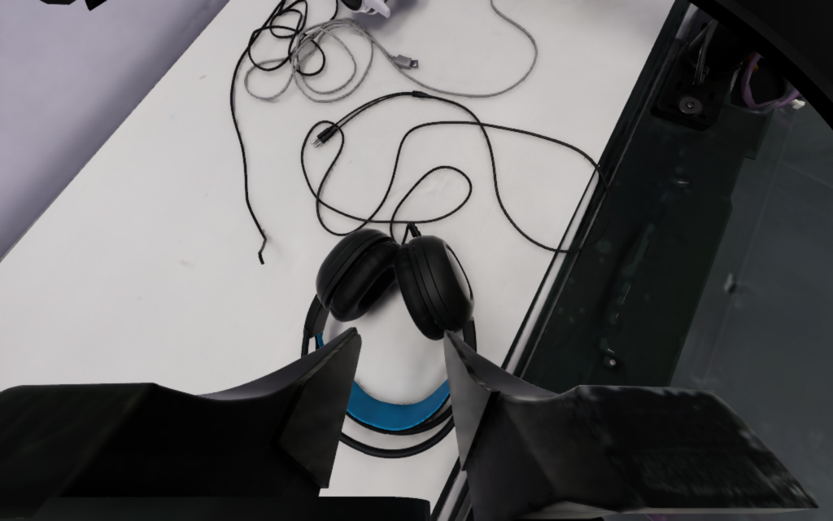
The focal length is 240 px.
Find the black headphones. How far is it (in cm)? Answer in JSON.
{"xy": [349, 276], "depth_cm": 22.1}
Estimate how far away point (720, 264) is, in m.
0.279
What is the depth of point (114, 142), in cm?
40.7
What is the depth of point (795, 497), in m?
0.027
